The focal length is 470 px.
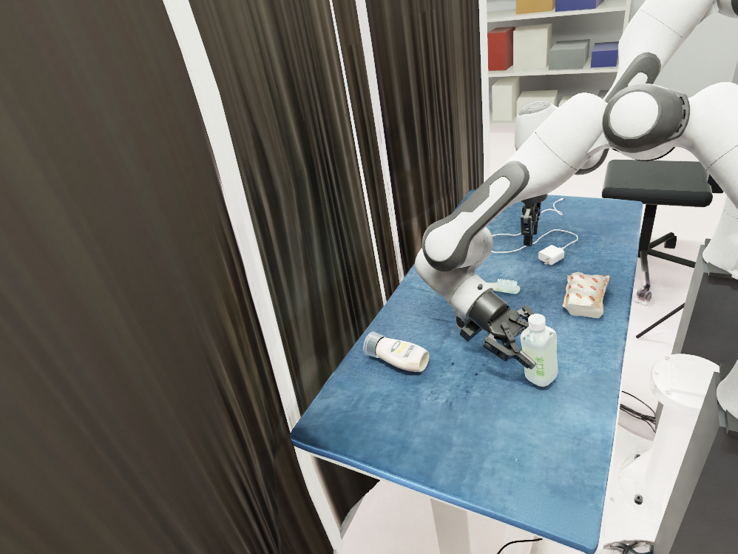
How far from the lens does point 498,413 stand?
916 millimetres

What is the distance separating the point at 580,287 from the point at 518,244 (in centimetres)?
31.2

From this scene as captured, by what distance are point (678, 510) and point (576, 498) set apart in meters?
0.500

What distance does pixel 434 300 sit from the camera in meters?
1.247

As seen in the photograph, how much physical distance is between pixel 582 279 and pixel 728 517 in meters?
0.576

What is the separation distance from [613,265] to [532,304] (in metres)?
0.277

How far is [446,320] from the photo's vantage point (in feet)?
3.847

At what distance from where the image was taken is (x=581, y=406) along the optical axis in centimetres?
89.2

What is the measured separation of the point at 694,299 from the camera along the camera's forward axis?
1228 millimetres

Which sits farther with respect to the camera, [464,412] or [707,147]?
[464,412]

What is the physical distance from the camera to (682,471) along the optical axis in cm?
104.9

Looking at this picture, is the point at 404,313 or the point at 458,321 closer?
the point at 458,321

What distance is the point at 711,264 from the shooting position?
115.3 cm

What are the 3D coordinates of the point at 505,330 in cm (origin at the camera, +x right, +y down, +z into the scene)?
(27.9, 10.8, 93.9)

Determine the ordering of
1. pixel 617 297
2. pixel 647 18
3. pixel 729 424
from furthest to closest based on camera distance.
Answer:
pixel 617 297 > pixel 647 18 > pixel 729 424

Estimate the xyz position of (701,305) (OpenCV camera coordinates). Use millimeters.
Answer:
(892, 77, 1203)

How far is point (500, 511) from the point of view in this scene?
0.758 metres
